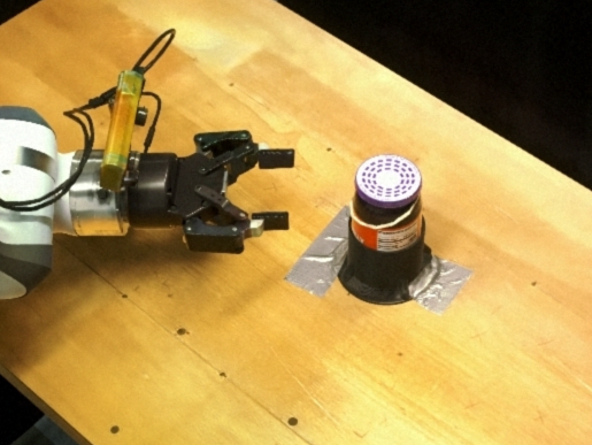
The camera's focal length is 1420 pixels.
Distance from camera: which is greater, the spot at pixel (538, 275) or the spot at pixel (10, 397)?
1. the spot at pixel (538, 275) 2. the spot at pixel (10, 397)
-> 2. the spot at pixel (10, 397)
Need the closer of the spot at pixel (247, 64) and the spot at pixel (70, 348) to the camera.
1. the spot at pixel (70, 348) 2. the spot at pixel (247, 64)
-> 1. the spot at pixel (70, 348)
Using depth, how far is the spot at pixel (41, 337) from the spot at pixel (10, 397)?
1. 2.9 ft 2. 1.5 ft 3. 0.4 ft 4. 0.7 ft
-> 1. 2.9 ft
